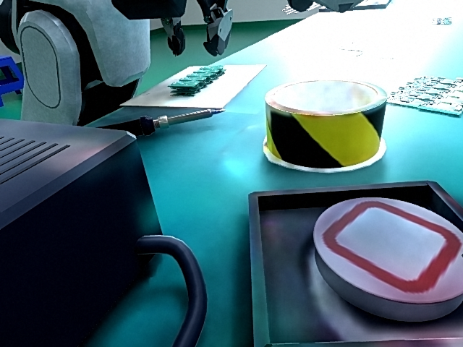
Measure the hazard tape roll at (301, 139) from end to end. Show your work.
Real span ≈ 8.1 cm
Edges: (266, 123), (382, 126)
Span in pixels = √((382 − 266)² + (126 − 123)²) = 116 px
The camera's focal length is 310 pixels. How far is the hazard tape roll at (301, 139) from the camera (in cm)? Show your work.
Distance from the camera = focal length × real span / span in pixels = 310 × 8.1 / 116 = 21.6 cm
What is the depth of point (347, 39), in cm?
65.0
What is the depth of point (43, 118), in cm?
69.0
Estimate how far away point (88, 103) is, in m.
0.912
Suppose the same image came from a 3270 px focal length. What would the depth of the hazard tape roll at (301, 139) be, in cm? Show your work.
Distance from the camera = focal length × real span / span in pixels = 3270 × 8.1 / 116 = 228.3 cm
